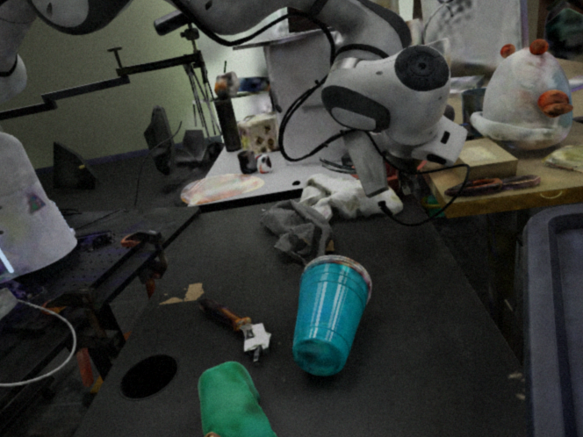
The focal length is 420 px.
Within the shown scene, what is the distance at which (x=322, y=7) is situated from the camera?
605 millimetres

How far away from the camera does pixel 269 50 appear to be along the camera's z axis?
4.410 feet

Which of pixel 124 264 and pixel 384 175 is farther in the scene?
pixel 124 264

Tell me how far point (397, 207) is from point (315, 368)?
42.7cm

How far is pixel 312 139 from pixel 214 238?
0.686 m

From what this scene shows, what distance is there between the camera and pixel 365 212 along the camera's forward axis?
817 mm

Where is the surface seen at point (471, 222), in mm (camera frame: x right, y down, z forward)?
(946, 22, 2217)

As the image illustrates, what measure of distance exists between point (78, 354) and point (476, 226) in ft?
6.486

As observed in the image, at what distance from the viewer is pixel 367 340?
1.698 feet

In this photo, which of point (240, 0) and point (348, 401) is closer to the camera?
point (348, 401)

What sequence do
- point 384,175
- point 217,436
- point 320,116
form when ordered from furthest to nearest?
1. point 320,116
2. point 384,175
3. point 217,436

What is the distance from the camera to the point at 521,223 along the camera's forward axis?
201.0 cm

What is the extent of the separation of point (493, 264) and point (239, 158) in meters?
0.881

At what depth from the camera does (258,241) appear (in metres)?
0.816

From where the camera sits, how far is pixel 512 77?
0.861 meters

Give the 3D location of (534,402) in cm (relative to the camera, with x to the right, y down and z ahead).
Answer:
(17.6, 13.3, 30.3)

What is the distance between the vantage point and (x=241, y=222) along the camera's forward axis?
0.916 meters

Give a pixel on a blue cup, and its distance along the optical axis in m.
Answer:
(323, 324), 0.461 m
